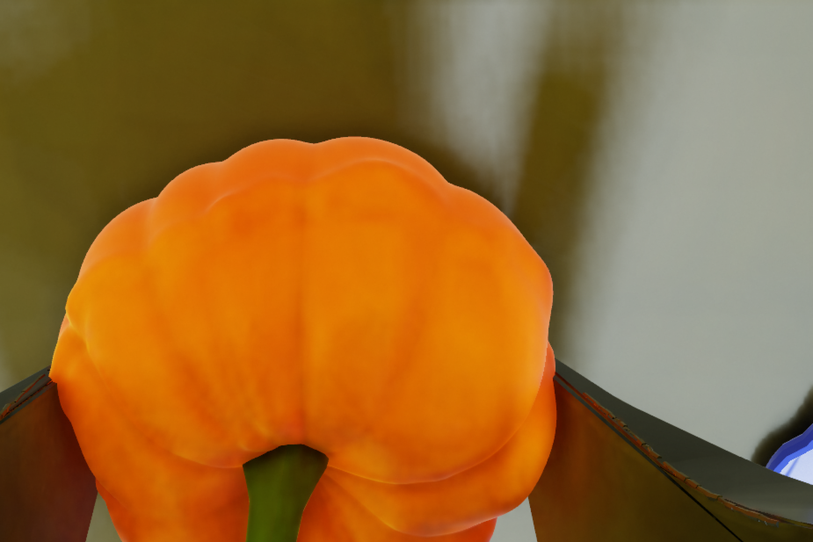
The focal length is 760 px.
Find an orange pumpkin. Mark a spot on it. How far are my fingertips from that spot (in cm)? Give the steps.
Where the fingertips would meet: at (314, 336), depth ≈ 14.5 cm
Orange pumpkin: at (199, 362), depth ≈ 9.9 cm
Ahead = object depth - fingertip depth = 9.9 - 14.5 = -4.6 cm
Right of the fingertips ≈ -1.2 cm
Down from the fingertips ≈ 0.3 cm
Distance = sqrt(ahead^2 + right^2 + down^2) = sqrt((-4.6)^2 + (-1.2)^2 + 0.3^2) = 4.8 cm
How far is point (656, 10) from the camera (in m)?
0.134
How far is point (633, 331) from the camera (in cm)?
17.1
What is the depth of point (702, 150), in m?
0.149
